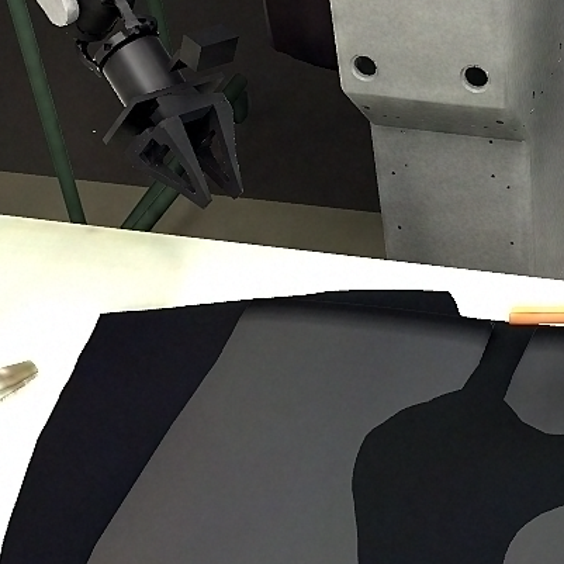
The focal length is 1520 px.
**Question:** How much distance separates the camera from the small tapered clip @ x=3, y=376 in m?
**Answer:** 1.46

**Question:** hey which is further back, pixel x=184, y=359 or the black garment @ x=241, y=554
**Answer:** pixel x=184, y=359

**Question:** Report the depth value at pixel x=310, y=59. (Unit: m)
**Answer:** 2.57

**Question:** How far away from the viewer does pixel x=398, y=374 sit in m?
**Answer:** 1.34

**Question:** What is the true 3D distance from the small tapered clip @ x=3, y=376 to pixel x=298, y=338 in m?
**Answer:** 0.29

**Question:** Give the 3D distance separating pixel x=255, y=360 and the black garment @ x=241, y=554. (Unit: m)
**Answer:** 0.26

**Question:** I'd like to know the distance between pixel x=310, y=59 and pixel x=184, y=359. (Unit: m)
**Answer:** 1.24

